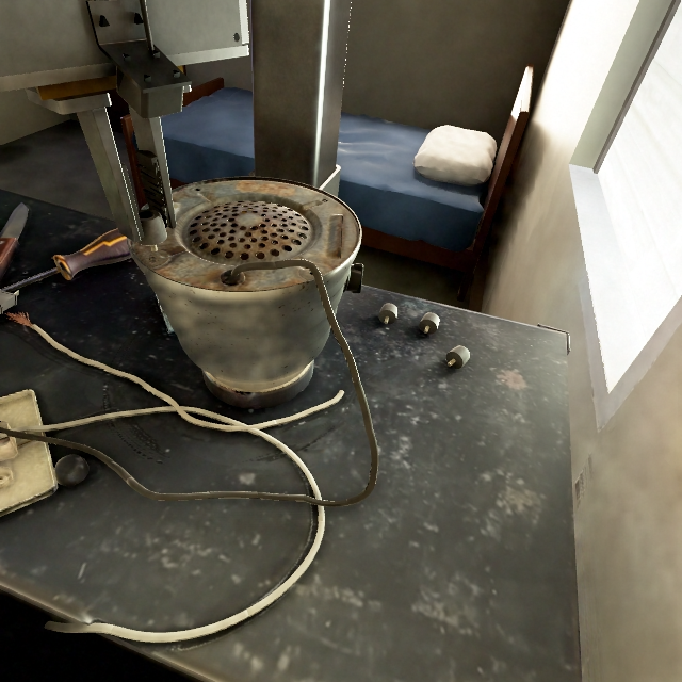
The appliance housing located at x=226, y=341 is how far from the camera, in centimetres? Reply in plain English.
Approximately 34.9 centimetres.
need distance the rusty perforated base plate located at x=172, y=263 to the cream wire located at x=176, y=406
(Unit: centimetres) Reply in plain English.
15.5 centimetres or so.
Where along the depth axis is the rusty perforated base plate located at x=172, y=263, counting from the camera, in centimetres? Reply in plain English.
Maybe 32.6 centimetres.
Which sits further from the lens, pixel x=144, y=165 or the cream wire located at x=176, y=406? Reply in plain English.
The cream wire located at x=176, y=406 is the farther one.
